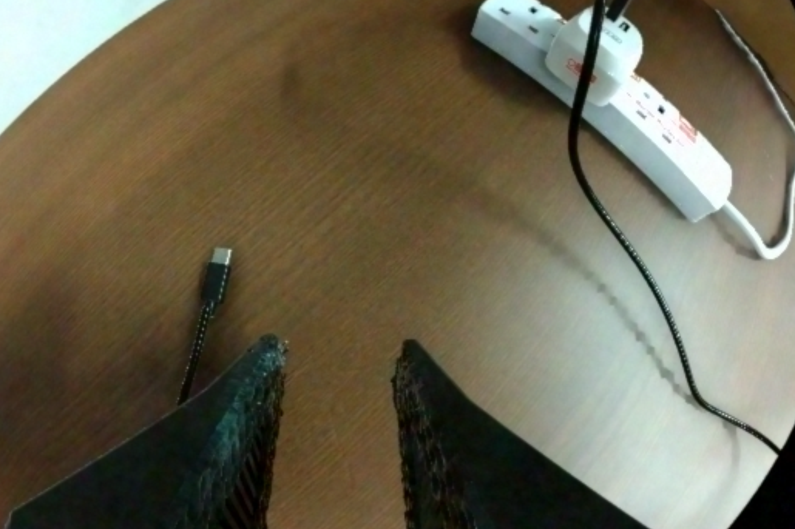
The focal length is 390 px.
end effector to the white power strip located at <650, 141> axial (inches): 4.6
lateral correction for the white power strip located at <650, 141>: right
the black usb charging cable located at <601, 0> lateral position vs fingertips (inches; use signs: + is right): 3.2
gripper-frame vertical shift to the white power strip located at <650, 141> (inches; positive means up): 1.4
point <47, 219> horizontal offset from tool tip (inches; positive means right): -7.0
point <361, 5> vertical misalignment, end effector frame (inches; use signs: + is up): 4.0
L/R of point <531, 364> w.r.t. gripper: right
